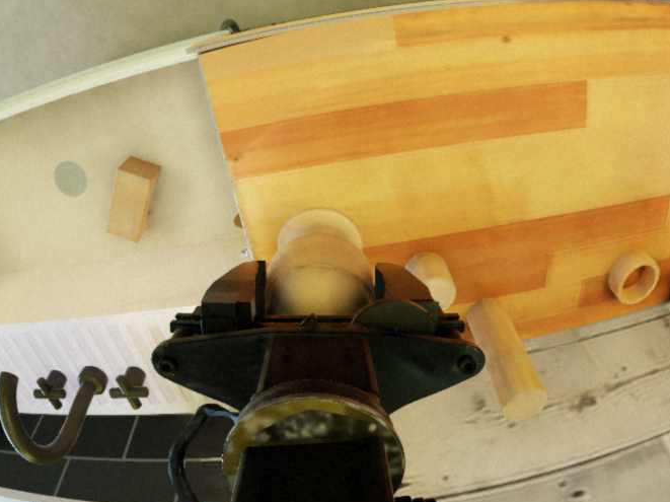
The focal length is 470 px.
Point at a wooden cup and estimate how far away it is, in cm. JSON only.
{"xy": [310, 247], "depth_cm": 18.6}
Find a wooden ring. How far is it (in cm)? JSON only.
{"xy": [634, 295], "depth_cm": 30.6}
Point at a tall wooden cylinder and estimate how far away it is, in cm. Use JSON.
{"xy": [520, 400], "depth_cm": 24.0}
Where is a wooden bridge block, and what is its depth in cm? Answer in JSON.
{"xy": [137, 178], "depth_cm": 33.8}
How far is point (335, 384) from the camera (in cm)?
9.3
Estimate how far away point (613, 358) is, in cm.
29.5
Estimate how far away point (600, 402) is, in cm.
26.6
